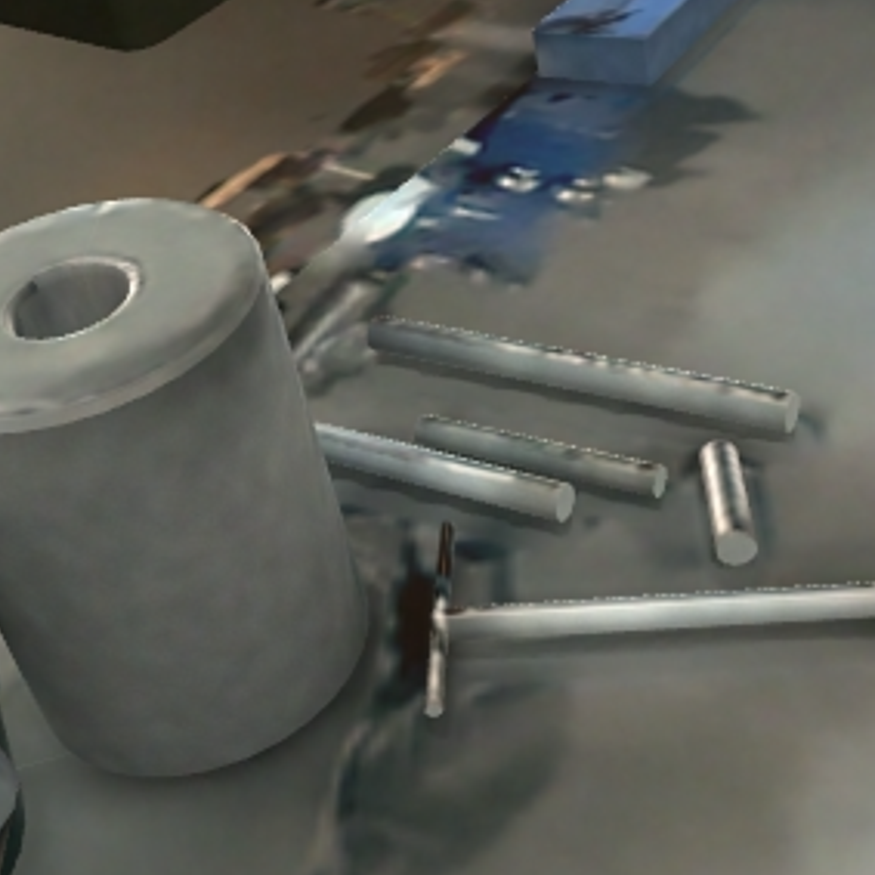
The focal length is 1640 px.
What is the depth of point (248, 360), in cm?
67.9
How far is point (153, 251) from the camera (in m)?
0.72
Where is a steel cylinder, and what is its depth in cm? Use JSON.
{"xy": [81, 431], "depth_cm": 63.9}
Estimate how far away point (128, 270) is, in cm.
71.1
